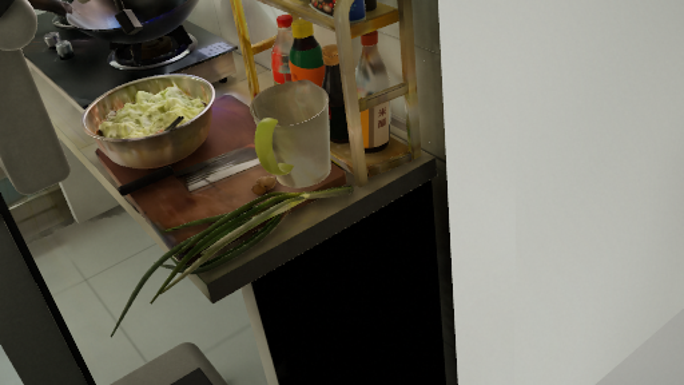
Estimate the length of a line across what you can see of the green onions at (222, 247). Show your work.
Real size ≈ 6.9 cm
Edges: (210, 226), (230, 260)
Apparent size = √((230 - 210)² + (260 - 226)²) = 39 px
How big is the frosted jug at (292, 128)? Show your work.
Real size ≈ 19.6 cm
Edges: (286, 82), (300, 186)
Apparent size = √((300 - 286)² + (186 - 82)²) = 105 px
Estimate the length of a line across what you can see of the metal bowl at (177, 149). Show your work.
Real size ≈ 24.4 cm
Edges: (94, 141), (213, 101)
Apparent size = √((213 - 94)² + (141 - 101)²) = 126 px
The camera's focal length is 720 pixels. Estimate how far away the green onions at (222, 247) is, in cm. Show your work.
Distance from the camera = focal length · real size / apparent size = 720 · 6.9 / 39 = 127.4 cm
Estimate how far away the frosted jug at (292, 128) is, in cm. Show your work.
Distance from the camera = focal length · real size / apparent size = 720 · 19.6 / 105 = 134.4 cm
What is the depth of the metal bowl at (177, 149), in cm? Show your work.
Distance from the camera = focal length · real size / apparent size = 720 · 24.4 / 126 = 139.4 cm
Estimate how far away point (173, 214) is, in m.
1.32
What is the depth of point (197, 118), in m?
1.41
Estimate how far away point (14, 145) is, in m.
1.14
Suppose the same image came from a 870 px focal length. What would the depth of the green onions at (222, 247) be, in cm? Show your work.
Distance from the camera = focal length · real size / apparent size = 870 · 6.9 / 39 = 153.9 cm
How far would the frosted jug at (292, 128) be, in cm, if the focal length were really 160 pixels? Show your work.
Distance from the camera = focal length · real size / apparent size = 160 · 19.6 / 105 = 29.9 cm
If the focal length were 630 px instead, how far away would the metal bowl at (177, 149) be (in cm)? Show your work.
Distance from the camera = focal length · real size / apparent size = 630 · 24.4 / 126 = 122.0 cm
